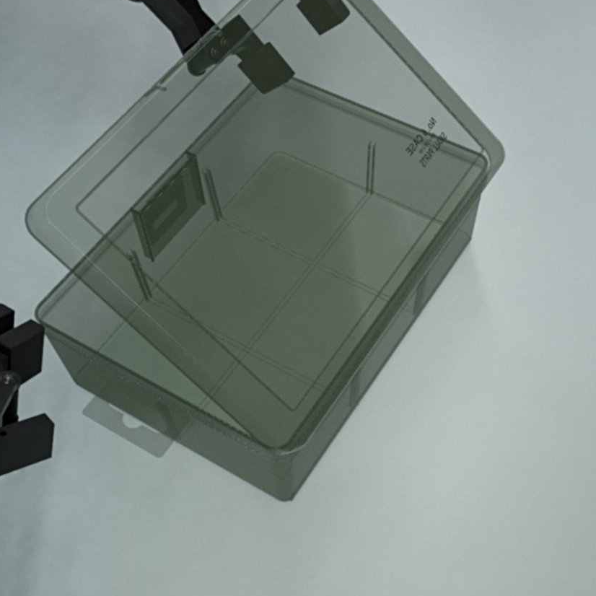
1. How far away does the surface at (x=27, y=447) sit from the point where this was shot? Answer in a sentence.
Its depth is about 0.298 metres.
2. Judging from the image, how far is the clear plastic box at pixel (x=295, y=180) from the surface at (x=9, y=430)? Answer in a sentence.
It's about 0.128 metres.
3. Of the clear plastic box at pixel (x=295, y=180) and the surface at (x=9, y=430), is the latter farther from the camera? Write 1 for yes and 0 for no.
0
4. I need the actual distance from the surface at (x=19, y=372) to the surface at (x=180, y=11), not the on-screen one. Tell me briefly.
Straight line: 0.157 metres.
